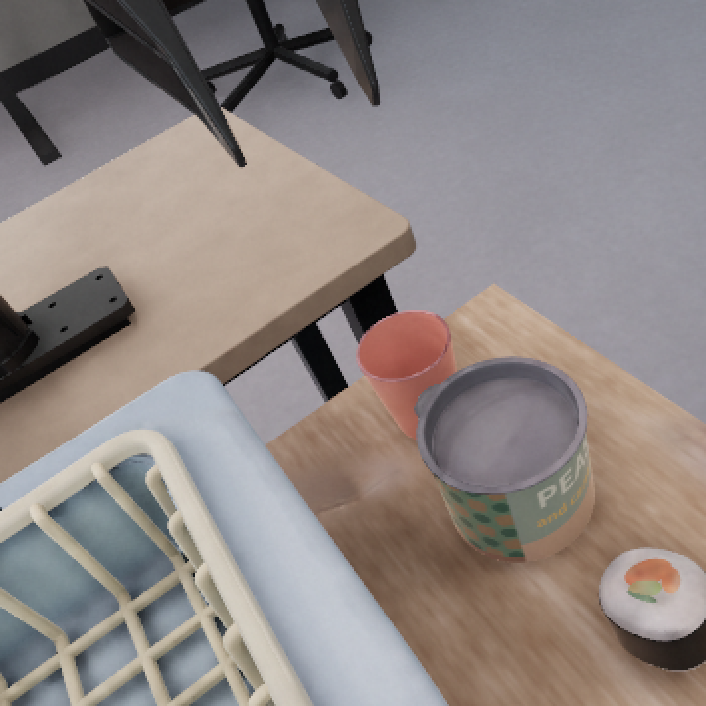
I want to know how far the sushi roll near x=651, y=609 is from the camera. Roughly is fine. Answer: ~0.22 m
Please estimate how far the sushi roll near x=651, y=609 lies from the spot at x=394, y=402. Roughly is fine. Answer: ~0.14 m
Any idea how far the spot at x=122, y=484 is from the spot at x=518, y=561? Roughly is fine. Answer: ~0.16 m
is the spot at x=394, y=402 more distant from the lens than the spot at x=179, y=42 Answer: Yes
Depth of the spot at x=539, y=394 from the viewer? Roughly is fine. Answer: ~0.28 m
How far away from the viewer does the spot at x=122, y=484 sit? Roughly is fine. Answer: ~0.28 m
